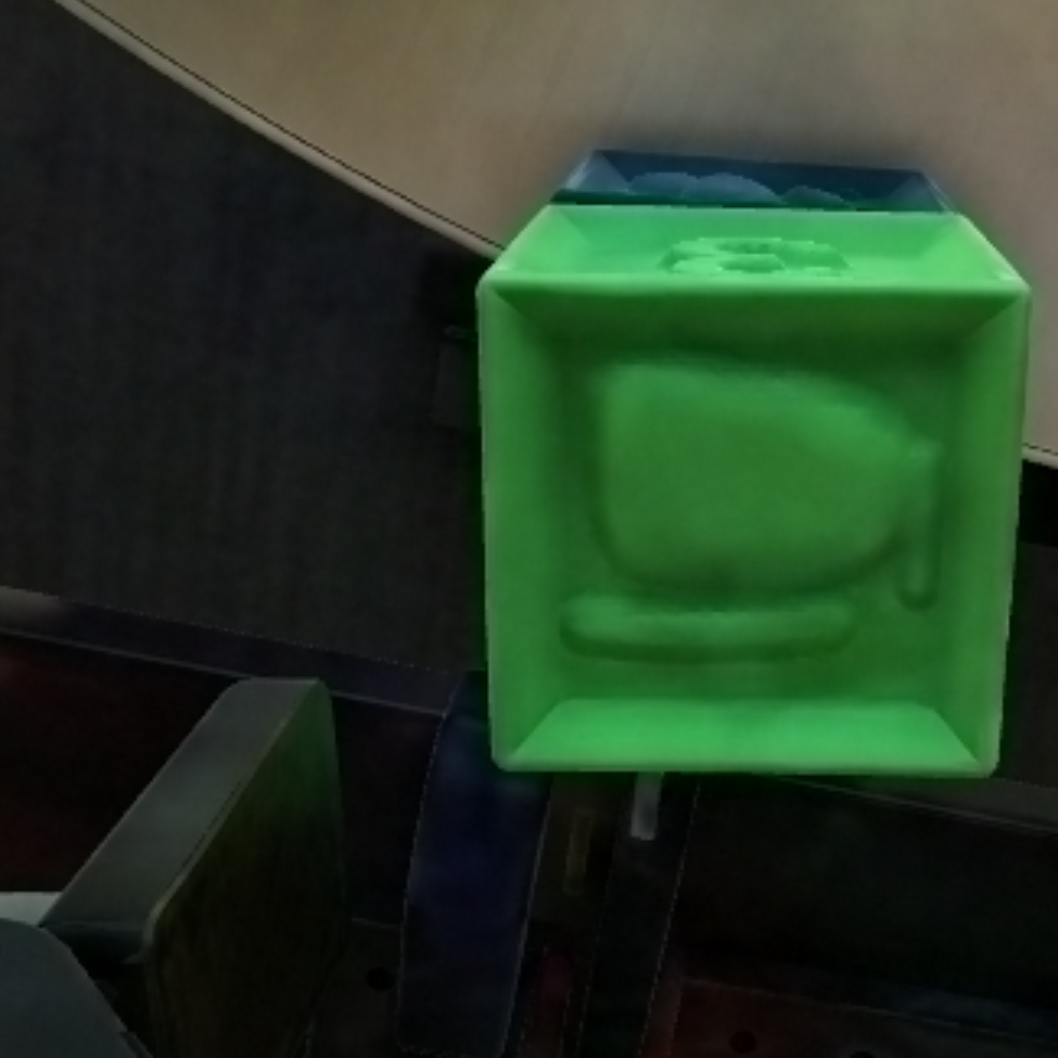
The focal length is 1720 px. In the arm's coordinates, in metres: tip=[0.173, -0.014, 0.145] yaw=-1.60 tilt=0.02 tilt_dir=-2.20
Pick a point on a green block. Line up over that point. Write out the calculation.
Green block: pixel (769, 532)
Going straight down, the gripper lands at: (842, 562)
Gap right in the image: about -0.007 m
Gap up in the image: about 0.004 m
Image right, in the arm's axes = (cos(yaw), sin(yaw)) = (cos(-1.60), sin(-1.60)) = (-0.029, -1.000)
Image up, in the arm's axes = (-sin(yaw), cos(yaw)) = (1.000, -0.029)
Move = gap right * image right + gap up * image up = -0.007 * (-0.029, -1.000) + 0.004 * (1.000, -0.029) = (0.004, 0.007) m
Goal = tip + move = (0.173, -0.014) + (0.004, 0.007) = (0.177, -0.007) m
Length of the move = sqrt(0.004^2 + 0.007^2) = 0.008 m
Lined up before the move (within 0.02 m)? 0.008 < 0.02, so yes
